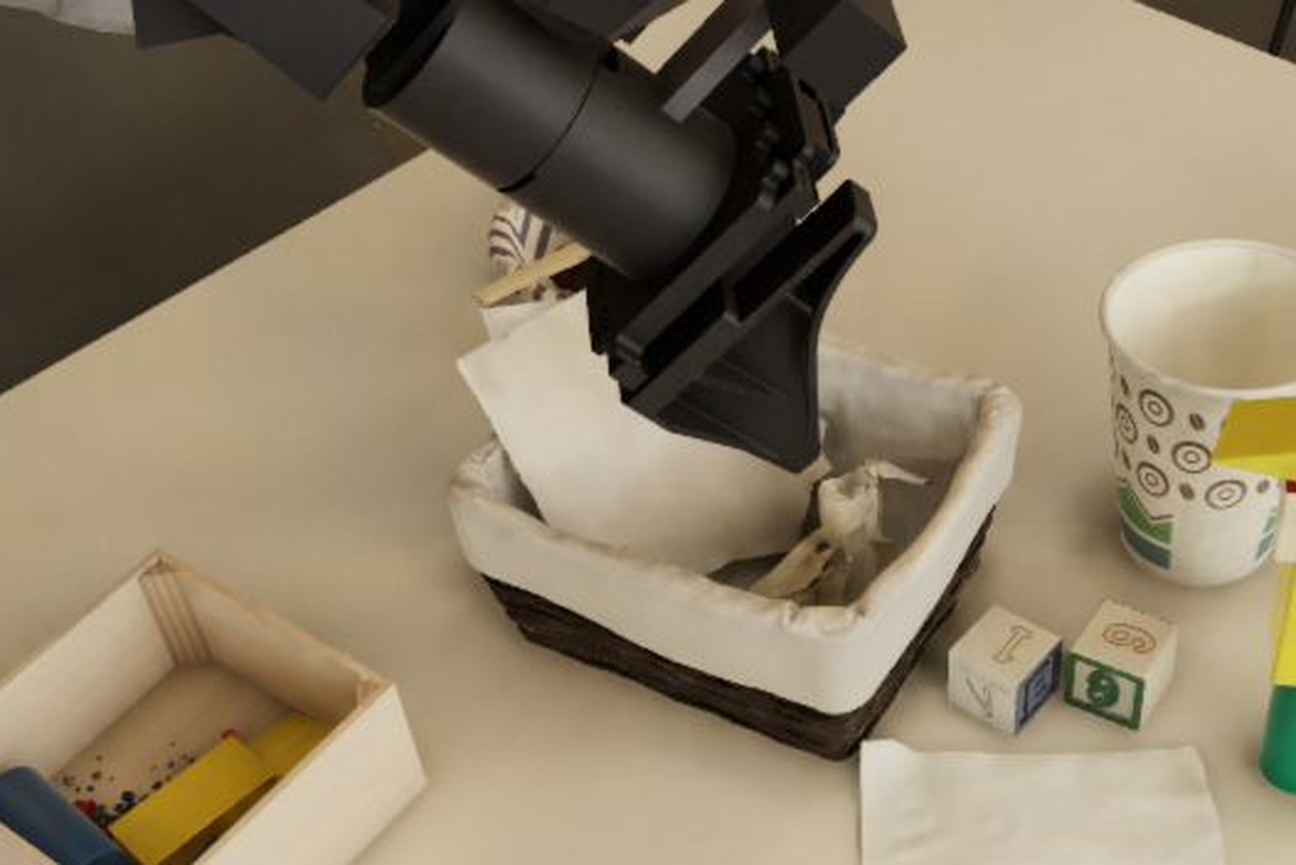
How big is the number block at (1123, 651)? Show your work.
True size ≈ 4.2 cm
Edge pixels: (1098, 716), (1140, 611)
Size in the image = √((1140 - 1098)² + (716 - 611)²) = 113 px
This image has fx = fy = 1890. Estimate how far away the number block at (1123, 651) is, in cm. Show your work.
Depth = focal length · true size / size in the image = 1890 · 4.2 / 113 = 70.2 cm
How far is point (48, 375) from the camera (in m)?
0.953
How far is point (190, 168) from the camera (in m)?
1.373
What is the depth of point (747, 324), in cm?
59.1
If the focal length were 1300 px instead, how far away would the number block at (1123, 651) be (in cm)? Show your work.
Depth = focal length · true size / size in the image = 1300 · 4.2 / 113 = 48.3 cm
